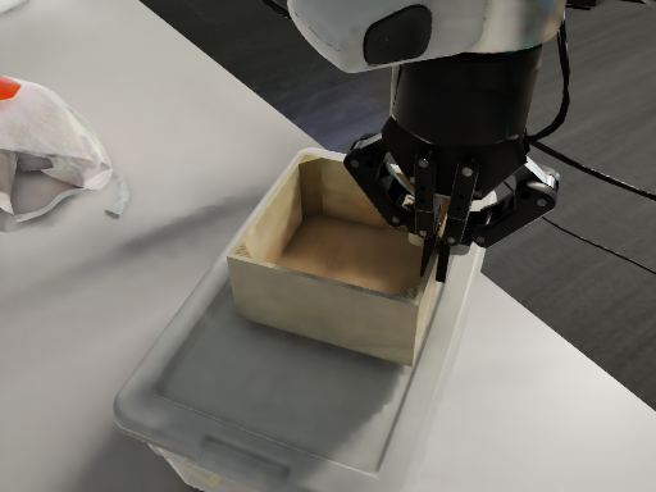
> does the surface at (x=342, y=41) sit closer to the lens than the white crumpled bag at (x=42, y=119) does
A. Yes
B. No
A
> Measure how much further back the surface at (x=528, y=304) is relative to the surface at (x=200, y=139).
A. 438.2 centimetres
B. 182.3 centimetres
C. 282.7 centimetres
D. 117.6 centimetres
D
> delta depth the surface at (x=655, y=374) vs the surface at (x=121, y=354)?
A. 86.3 centimetres
B. 123.7 centimetres
B
> distance camera the surface at (x=145, y=203)
A. 313.8 centimetres
B. 153.3 centimetres
C. 642.6 centimetres
D. 74.9 centimetres
D
> What distance is there between the surface at (x=528, y=304) and the white crumpled bag at (x=42, y=119)?
A. 302.4 centimetres
B. 166.2 centimetres
B
> What is the distance between the camera and the surface at (x=132, y=347)?
A. 214.6 centimetres
B. 409.1 centimetres
C. 59.0 centimetres
D. 112.5 centimetres
C
> How far off is the surface at (x=342, y=41) from the surface at (x=121, y=354)?
A. 63.1 centimetres
B. 135.5 centimetres
C. 43.0 centimetres
D. 92.5 centimetres
C
